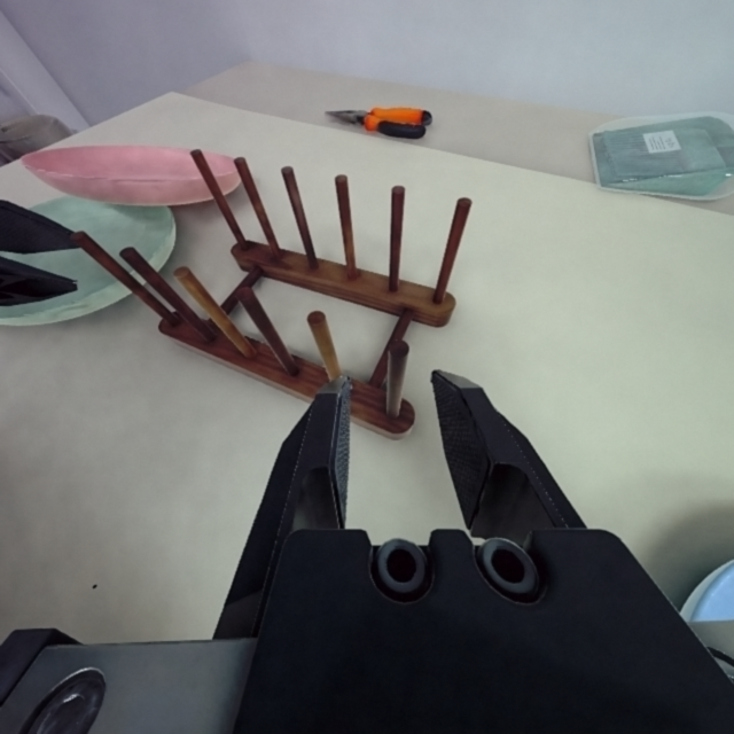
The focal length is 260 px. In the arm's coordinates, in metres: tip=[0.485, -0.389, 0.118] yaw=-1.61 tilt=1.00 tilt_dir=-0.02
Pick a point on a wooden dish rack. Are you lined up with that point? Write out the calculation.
Wooden dish rack: at (431, 312)
Where the gripper would land if lowered straight down: (386, 429)
Gap right in the image ≈ 0.038 m
Gap up in the image ≈ 0.092 m
Image right, in the arm's axes = (cos(yaw), sin(yaw)) = (cos(-1.61), sin(-1.61)) = (-0.039, -0.999)
Image up, in the arm's axes = (-sin(yaw), cos(yaw)) = (0.999, -0.039)
Move = gap right × image right + gap up × image up = 0.038 × (-0.039, -0.999) + 0.092 × (0.999, -0.039) = (0.090, -0.042) m
Target = tip + move = (0.485, -0.389) + (0.090, -0.042) = (0.575, -0.431) m
Length of the move = √(0.090² + (-0.042)²) = 0.099 m
Lined up (within 0.02 m)? 0.099 ≥ 0.02, so no
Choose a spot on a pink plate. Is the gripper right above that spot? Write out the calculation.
Pink plate: at (61, 165)
Where the gripper would land if lowered straight down: (386, 429)
Gap right in the image ≈ -0.334 m
Gap up in the image ≈ 0.273 m
Image right, in the arm's axes = (cos(yaw), sin(yaw)) = (cos(-1.61), sin(-1.61)) = (-0.039, -0.999)
Image up, in the arm's axes = (-sin(yaw), cos(yaw)) = (0.999, -0.039)
Move = gap right × image right + gap up × image up = -0.334 × (-0.039, -0.999) + 0.273 × (0.999, -0.039) = (0.286, 0.323) m
Target = tip + move = (0.485, -0.389) + (0.286, 0.323) = (0.771, -0.066) m
Length of the move = √(0.286² + 0.323²) = 0.431 m
Lined up (within 0.02 m)? 0.431 ≥ 0.02, so no
